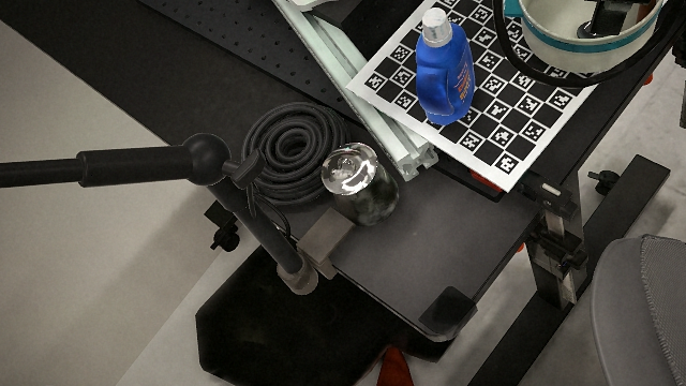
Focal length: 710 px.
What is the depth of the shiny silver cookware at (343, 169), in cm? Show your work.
Physical span ≈ 5.5 cm
Edges: (321, 169), (377, 169)
Apparent span = 377 - 321 = 56 px
Depth = focal length · physical span / apparent span = 710 · 5.5 / 56 = 69.7 cm
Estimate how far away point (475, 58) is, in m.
0.70
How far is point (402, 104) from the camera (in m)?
0.70
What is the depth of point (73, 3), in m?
1.05
